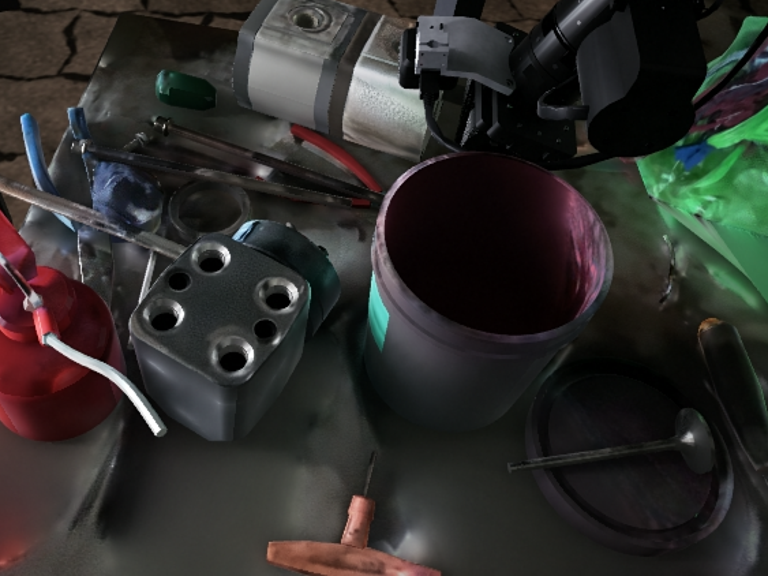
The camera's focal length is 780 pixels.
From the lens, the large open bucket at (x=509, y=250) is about 51.6 cm away.
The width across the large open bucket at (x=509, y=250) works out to 12.4 cm.
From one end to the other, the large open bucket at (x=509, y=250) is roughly 17.4 cm.
